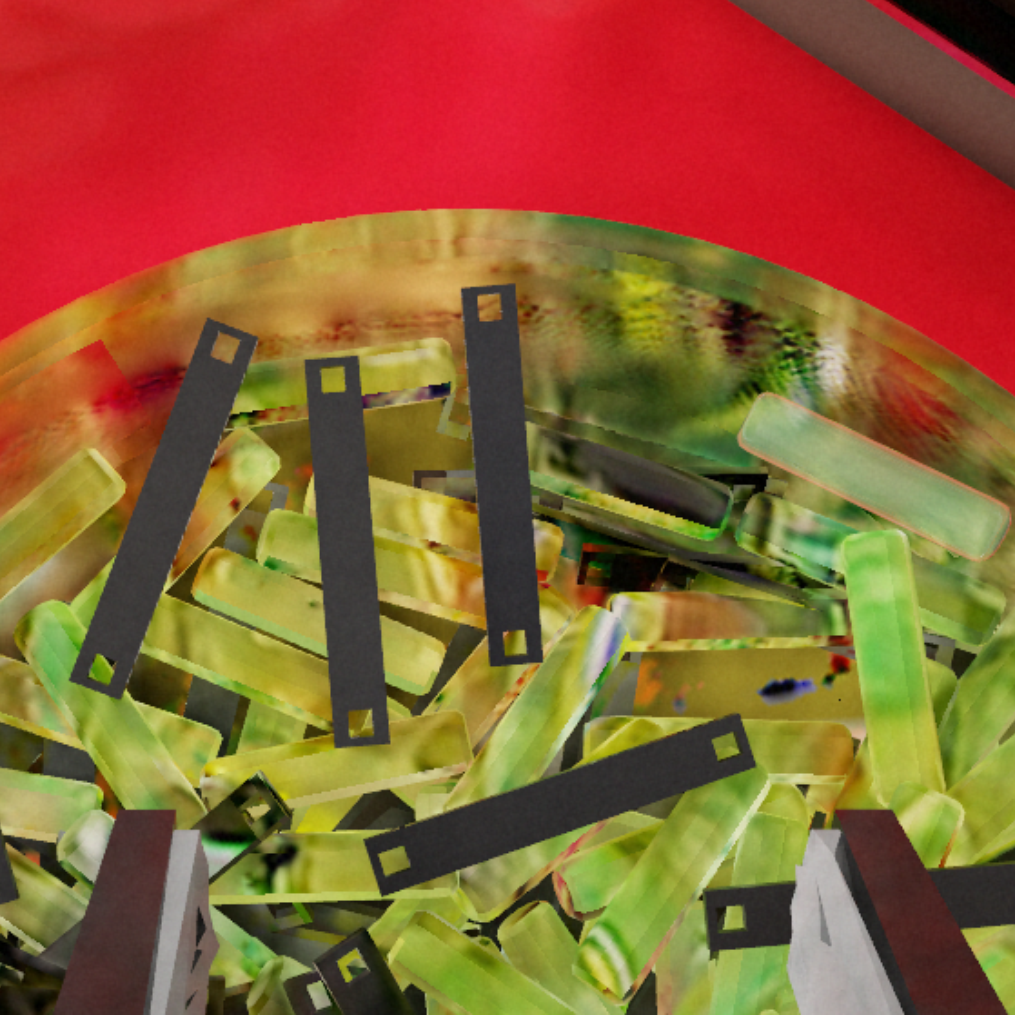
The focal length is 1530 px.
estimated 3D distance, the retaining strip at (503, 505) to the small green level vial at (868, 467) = 2 inches
